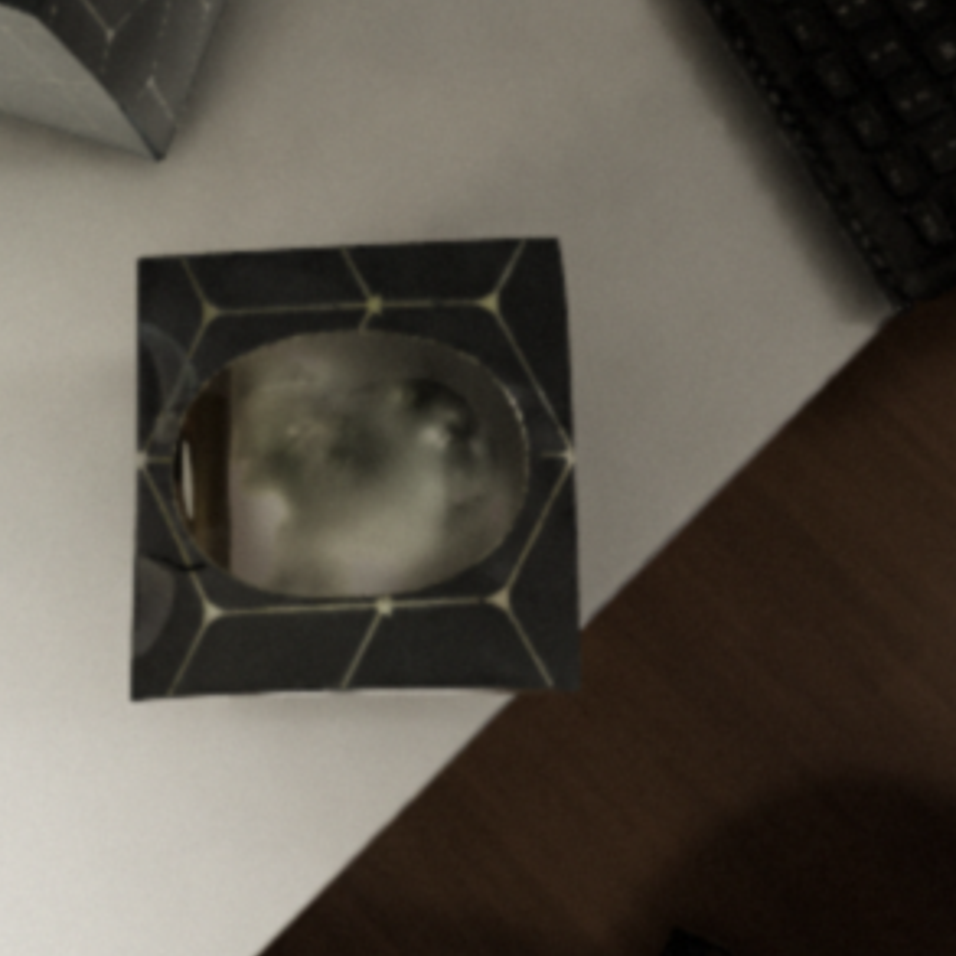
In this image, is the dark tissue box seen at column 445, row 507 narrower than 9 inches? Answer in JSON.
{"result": true}
